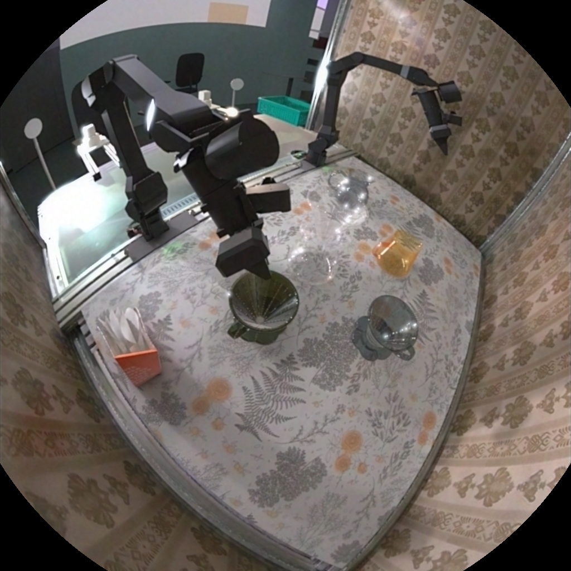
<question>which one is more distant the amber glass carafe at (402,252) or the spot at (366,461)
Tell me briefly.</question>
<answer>Probably the amber glass carafe at (402,252).</answer>
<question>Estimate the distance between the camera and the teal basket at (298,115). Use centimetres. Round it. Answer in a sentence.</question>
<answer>The camera is 93cm from the teal basket at (298,115).</answer>
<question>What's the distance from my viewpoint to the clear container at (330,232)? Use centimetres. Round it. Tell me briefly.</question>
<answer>Roughly 37cm.</answer>
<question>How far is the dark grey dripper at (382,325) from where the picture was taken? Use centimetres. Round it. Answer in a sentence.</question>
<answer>The camera is 42cm from the dark grey dripper at (382,325).</answer>
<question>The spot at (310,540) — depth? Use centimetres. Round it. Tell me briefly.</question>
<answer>Estimated at 21cm.</answer>
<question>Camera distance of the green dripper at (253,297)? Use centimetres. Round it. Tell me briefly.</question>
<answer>Approximately 39cm.</answer>
